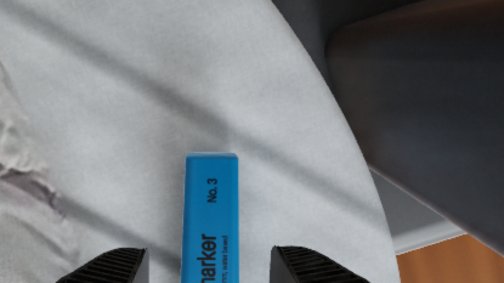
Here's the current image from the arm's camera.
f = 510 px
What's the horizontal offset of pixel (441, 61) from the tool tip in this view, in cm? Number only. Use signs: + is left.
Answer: -15.4
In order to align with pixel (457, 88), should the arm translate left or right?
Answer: right
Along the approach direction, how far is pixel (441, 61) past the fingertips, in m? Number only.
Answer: 0.156
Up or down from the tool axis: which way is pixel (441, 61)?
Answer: up
